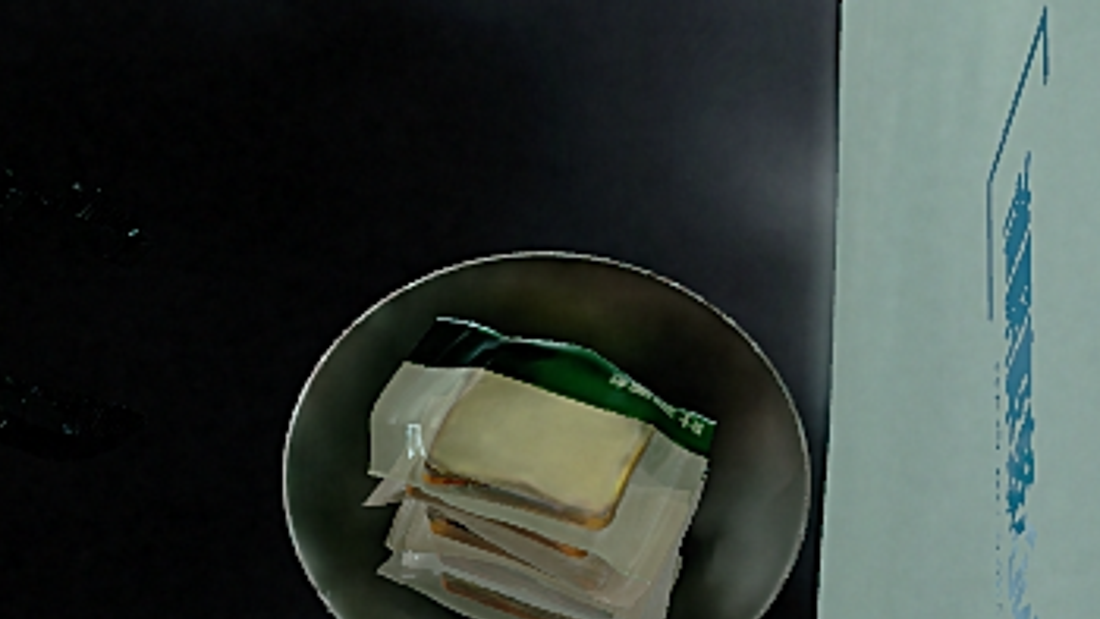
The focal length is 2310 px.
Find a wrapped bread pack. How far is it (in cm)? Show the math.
Location: (598, 488)
Endpoints: (393, 376), (694, 498)
Span in pixels = √((694 - 393)² + (498 - 376)²) = 325 px
True span ≈ 17.4 cm
Depth = focal length · true span / span in pixels = 2310 · 17.4 / 325 = 123.7 cm
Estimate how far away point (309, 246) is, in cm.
150.1
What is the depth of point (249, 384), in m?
1.451
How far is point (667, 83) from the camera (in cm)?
155.2
